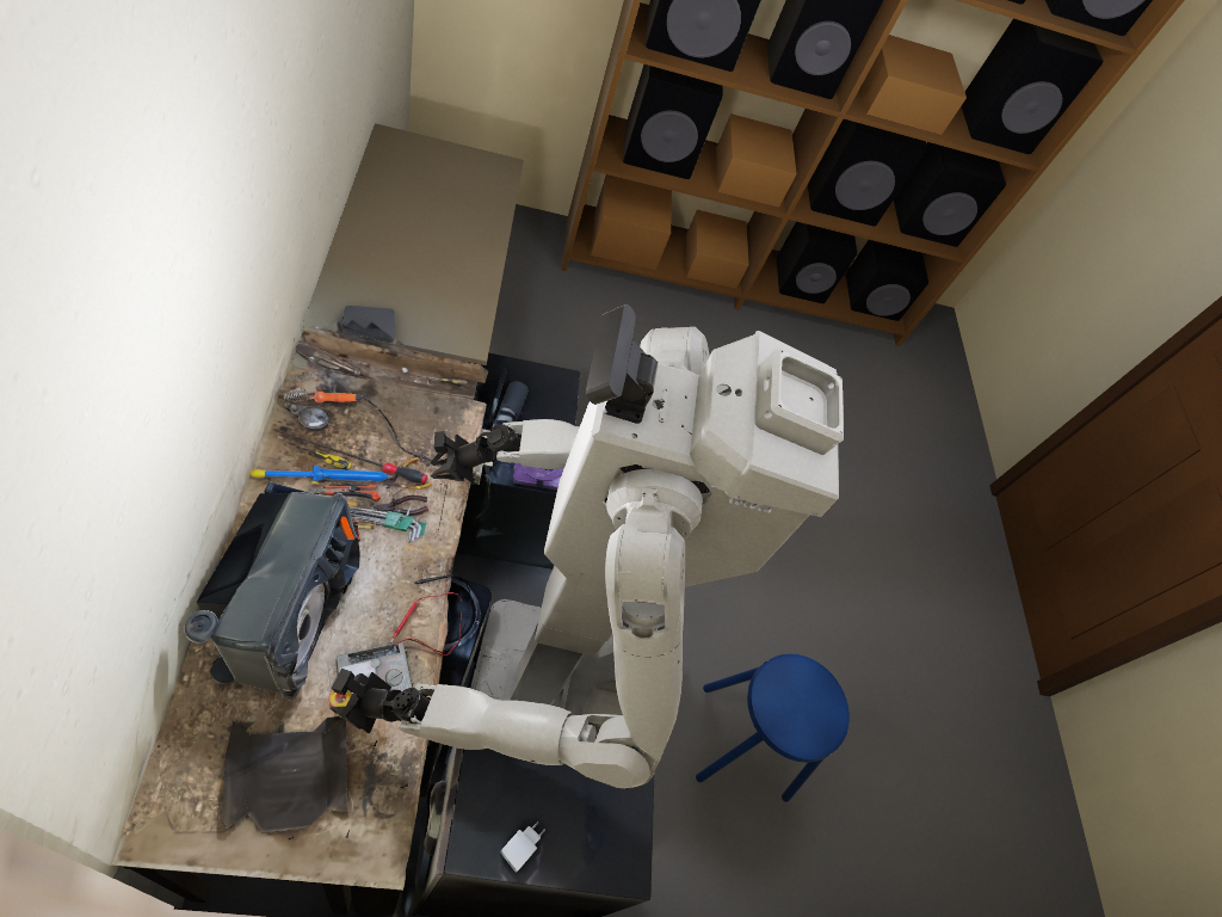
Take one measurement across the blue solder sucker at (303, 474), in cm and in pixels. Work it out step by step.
Real span ~ 32.4 cm
Edges: (250, 474), (386, 474)
Span in pixels = 386 - 250 = 136 px
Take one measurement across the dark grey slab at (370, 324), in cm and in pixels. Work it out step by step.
Real span ~ 14.3 cm
Edges: (342, 322), (394, 326)
Span in pixels = sqrt((394 - 342)**2 + (326 - 322)**2) = 52 px
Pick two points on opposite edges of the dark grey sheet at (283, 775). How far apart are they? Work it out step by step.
Real span ~ 19.4 cm
Edges: (282, 733), (285, 830)
Span in pixels = sqrt((285 - 282)**2 + (830 - 733)**2) = 97 px
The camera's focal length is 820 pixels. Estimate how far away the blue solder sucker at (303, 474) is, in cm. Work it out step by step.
Depth = focal length * real span / span in pixels = 820 * 32.4 / 136 = 195.4 cm
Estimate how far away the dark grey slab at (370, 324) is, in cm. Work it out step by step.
Depth = focal length * real span / span in pixels = 820 * 14.3 / 52 = 225.5 cm
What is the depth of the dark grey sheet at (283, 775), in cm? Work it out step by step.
Depth = focal length * real span / span in pixels = 820 * 19.4 / 97 = 164.0 cm
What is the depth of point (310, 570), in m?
1.68
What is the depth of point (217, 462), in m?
1.76
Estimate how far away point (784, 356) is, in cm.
123.6
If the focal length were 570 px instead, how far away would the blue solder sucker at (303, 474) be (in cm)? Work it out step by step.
Depth = focal length * real span / span in pixels = 570 * 32.4 / 136 = 135.8 cm
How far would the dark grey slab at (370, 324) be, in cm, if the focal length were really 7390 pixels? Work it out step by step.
Depth = focal length * real span / span in pixels = 7390 * 14.3 / 52 = 2032.2 cm
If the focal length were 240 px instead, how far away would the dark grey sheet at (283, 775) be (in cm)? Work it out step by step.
Depth = focal length * real span / span in pixels = 240 * 19.4 / 97 = 48.0 cm
